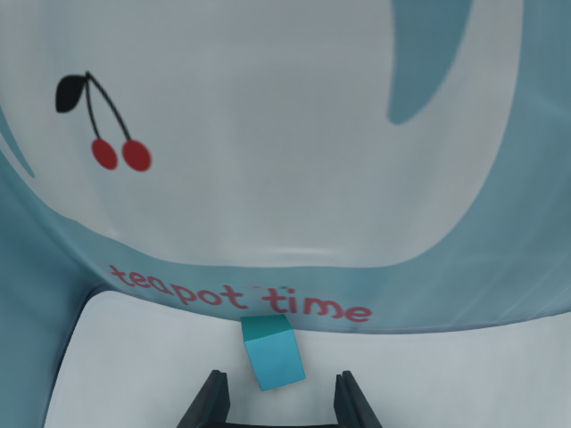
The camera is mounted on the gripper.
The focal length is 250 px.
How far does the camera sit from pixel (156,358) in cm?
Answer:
That's 14.5 centimeters.
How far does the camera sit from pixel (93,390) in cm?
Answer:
That's 11.9 centimeters.
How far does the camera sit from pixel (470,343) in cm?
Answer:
That's 14.5 centimeters.
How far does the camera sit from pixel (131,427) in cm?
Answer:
That's 10.6 centimeters.
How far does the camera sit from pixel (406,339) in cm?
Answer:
That's 15.5 centimeters.
